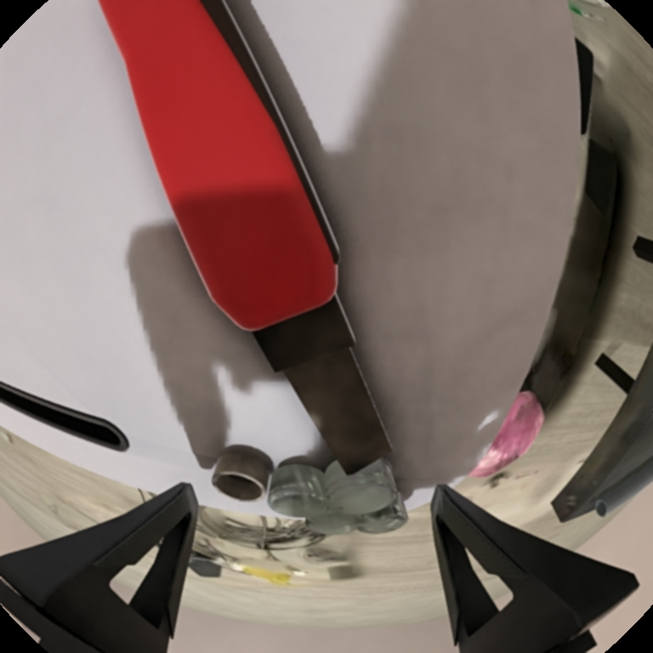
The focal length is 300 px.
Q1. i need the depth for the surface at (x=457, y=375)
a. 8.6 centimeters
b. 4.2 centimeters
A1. a

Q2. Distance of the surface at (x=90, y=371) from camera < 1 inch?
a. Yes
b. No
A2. b

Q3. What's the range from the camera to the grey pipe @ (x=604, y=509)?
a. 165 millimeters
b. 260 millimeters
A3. a

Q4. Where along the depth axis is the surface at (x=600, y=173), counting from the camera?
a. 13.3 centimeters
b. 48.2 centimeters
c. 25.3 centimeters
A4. c

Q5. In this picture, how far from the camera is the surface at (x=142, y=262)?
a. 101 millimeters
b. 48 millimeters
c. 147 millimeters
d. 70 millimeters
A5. d

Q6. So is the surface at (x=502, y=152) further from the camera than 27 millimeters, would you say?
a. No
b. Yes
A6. b

